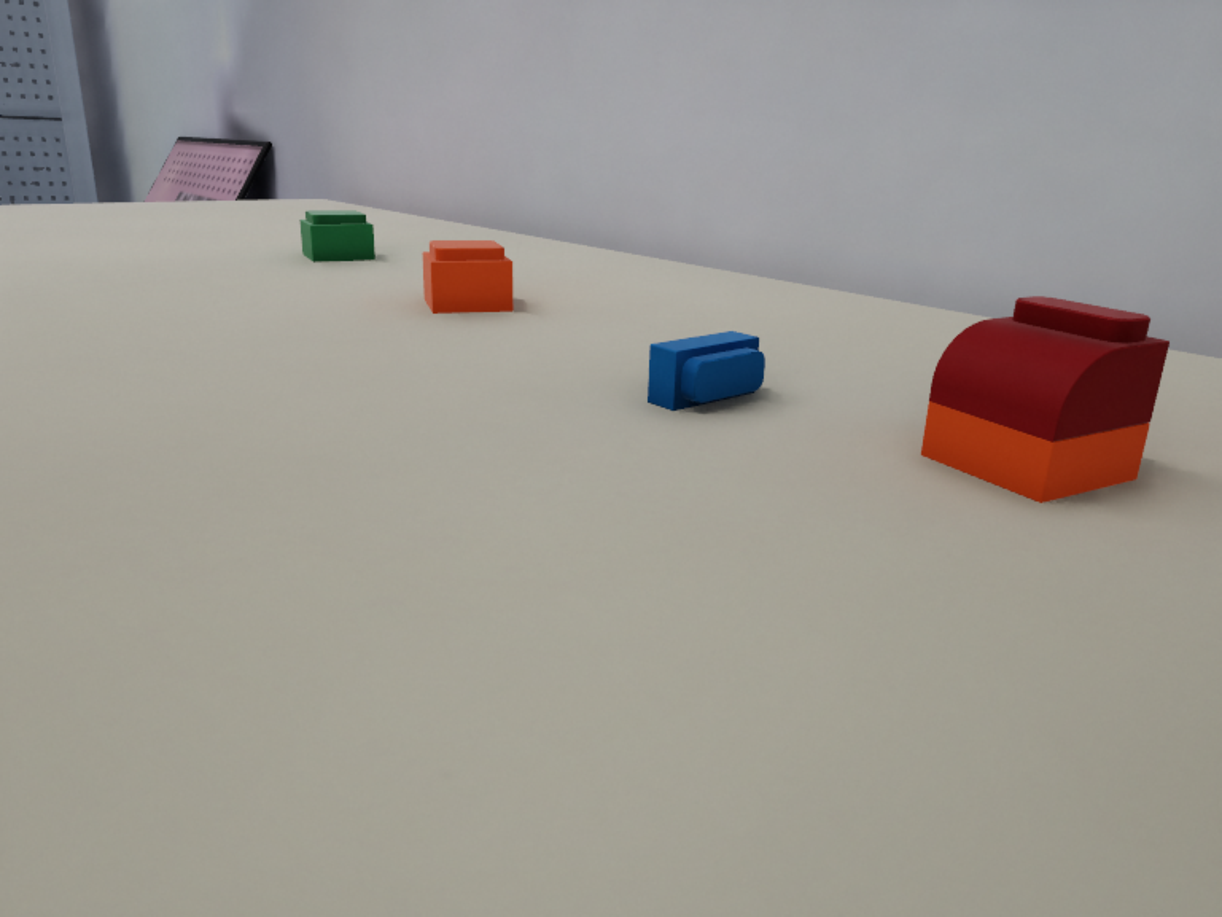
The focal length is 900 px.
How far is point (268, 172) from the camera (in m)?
1.016
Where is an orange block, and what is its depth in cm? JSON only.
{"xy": [471, 263], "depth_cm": 33.8}
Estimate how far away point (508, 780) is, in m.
0.096
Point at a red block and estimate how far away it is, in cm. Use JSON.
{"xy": [1079, 417], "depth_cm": 17.3}
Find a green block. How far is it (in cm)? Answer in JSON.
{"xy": [330, 231], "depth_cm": 45.8}
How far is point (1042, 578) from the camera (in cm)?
14.5
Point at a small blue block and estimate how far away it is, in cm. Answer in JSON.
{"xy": [719, 379], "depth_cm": 22.8}
